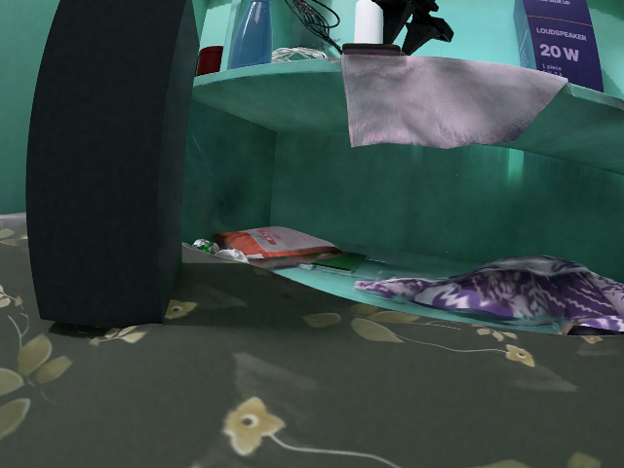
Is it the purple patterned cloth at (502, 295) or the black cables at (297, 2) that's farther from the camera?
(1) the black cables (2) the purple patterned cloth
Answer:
(1) the black cables
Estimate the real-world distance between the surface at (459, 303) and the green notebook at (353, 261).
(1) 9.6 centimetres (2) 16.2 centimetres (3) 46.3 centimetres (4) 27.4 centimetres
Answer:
(4) 27.4 centimetres
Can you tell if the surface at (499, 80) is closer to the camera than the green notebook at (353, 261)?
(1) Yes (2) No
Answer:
(1) Yes
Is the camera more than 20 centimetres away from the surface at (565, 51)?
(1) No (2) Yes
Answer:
(2) Yes
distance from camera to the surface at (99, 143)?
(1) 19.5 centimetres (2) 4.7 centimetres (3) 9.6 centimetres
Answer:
(1) 19.5 centimetres
